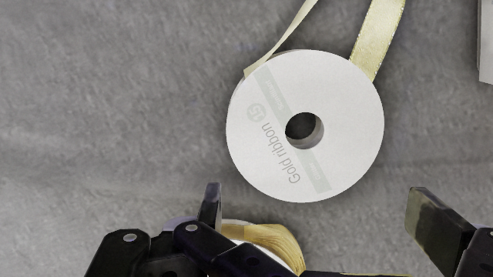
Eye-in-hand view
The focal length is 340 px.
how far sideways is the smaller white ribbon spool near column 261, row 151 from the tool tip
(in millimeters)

Left 24 mm.

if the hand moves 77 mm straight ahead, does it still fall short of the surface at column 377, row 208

No.

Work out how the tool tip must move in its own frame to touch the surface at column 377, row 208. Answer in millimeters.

Right 49 mm, down 28 mm, forward 37 mm.

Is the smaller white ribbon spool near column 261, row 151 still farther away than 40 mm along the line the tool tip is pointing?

No.

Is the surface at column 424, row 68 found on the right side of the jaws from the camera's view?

Yes.

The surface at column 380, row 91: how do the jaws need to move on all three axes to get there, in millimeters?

Right 44 mm, up 46 mm, forward 38 mm.

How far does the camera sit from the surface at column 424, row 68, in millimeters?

189 mm.

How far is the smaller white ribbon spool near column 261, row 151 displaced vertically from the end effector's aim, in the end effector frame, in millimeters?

Up 16 mm.

